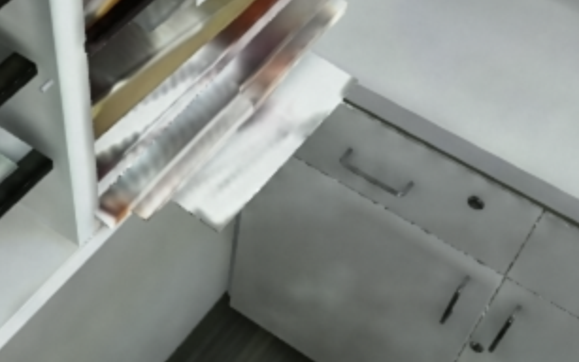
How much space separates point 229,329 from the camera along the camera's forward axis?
2.043 m

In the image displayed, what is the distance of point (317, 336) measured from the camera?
1.847 m

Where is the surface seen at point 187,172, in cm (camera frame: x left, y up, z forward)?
(5.6, 0.5, 51.9)

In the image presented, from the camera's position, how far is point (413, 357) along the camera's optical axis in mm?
1700

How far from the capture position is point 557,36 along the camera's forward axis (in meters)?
1.429

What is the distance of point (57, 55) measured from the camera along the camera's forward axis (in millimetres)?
383

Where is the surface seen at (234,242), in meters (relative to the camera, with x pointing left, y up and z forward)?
(0.107, -0.119, 1.837)

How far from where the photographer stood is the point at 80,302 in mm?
1338

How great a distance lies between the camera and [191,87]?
53.6cm

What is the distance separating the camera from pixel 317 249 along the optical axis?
5.417 ft

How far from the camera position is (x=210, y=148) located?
0.530 meters
